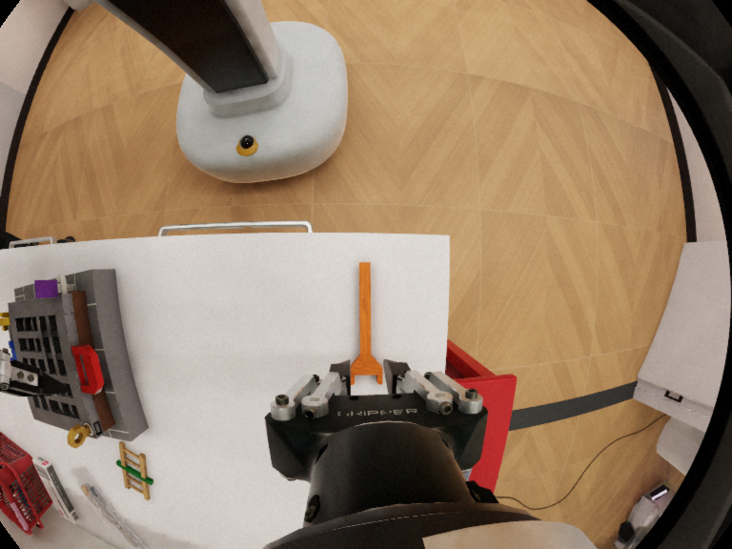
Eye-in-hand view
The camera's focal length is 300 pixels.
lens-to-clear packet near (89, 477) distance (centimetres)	26.1
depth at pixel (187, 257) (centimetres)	26.8
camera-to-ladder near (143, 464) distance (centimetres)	26.2
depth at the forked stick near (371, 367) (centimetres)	26.8
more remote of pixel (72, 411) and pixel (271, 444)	pixel (72, 411)
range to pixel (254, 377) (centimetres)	27.3
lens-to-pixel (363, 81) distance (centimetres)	101.1
